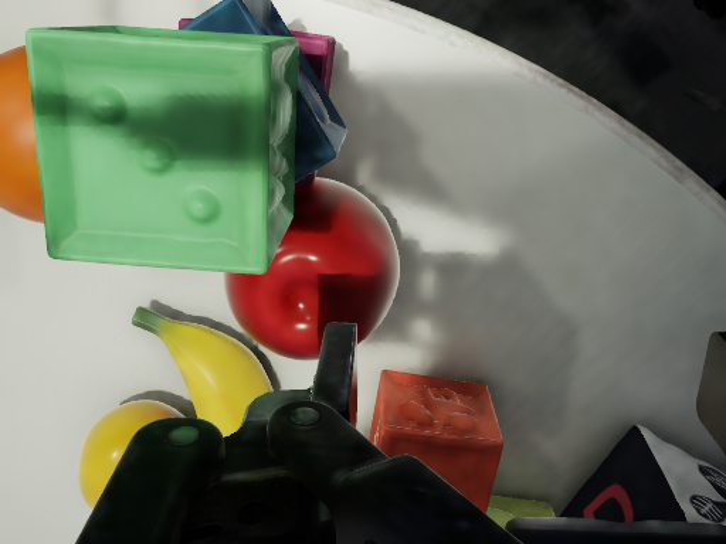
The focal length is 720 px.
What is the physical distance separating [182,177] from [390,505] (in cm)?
10.5

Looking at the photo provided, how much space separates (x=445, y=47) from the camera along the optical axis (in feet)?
1.003

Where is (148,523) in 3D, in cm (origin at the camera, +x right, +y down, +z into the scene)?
(-2.8, 3.2, 9.2)

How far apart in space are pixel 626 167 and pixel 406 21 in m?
0.116

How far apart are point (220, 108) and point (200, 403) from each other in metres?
0.198

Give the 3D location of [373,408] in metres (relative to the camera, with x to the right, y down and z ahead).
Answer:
(0.005, 0.069, 0.364)

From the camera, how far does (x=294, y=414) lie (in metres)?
0.116

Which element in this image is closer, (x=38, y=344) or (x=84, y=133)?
(x=84, y=133)

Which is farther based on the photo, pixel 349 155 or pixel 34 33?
pixel 349 155

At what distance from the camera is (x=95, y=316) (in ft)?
1.156

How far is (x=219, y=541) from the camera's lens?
114mm

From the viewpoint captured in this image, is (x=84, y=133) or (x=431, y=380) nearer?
(x=84, y=133)

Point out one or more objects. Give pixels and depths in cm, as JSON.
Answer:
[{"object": "green cube", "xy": [119, 118], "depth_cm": 16.4}, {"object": "blue cube", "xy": [316, 126], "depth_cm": 21.3}]

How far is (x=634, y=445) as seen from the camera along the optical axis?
0.349 meters

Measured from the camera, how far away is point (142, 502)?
9.7 centimetres

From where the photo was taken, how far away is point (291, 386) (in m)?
0.362

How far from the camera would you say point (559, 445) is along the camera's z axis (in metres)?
0.368
